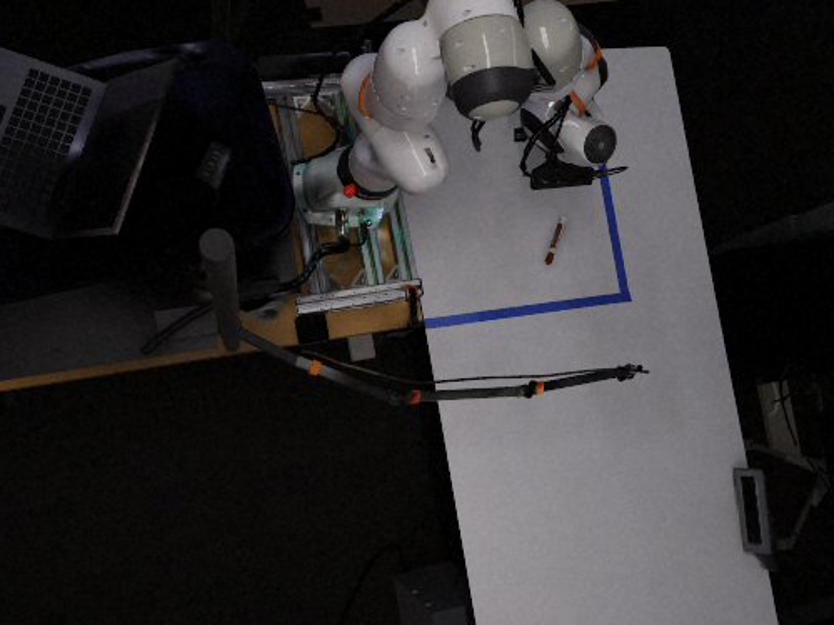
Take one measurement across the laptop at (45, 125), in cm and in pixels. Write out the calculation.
Actual span ≈ 30.6 cm
Opposite edges: (15, 229), (63, 68)
Apparent span = √((63 − 15)² + (229 − 68)²) = 168 px
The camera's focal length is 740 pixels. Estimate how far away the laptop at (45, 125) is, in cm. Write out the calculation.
Depth = focal length × actual span ÷ apparent span = 740 × 30.6 ÷ 168 = 134.8 cm
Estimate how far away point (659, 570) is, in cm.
177.3
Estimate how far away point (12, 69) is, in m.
1.299
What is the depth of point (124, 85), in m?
1.280
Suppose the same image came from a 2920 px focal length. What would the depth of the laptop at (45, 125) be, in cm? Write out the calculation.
Depth = focal length × actual span ÷ apparent span = 2920 × 30.6 ÷ 168 = 531.9 cm
